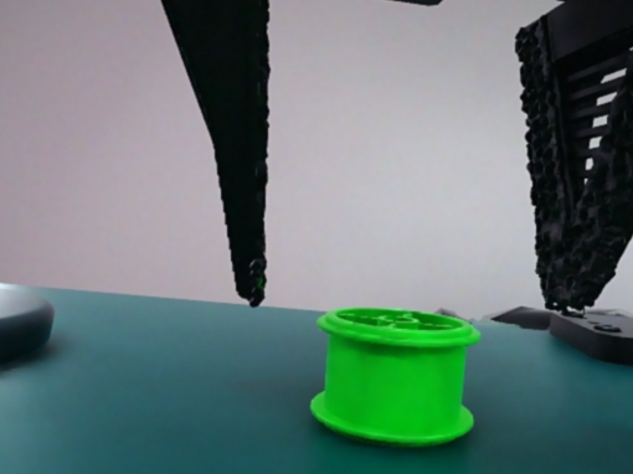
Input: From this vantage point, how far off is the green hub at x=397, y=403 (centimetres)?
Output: 9.7
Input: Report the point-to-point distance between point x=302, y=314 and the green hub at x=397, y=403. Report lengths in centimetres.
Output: 16.3
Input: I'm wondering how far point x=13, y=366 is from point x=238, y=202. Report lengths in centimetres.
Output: 8.7
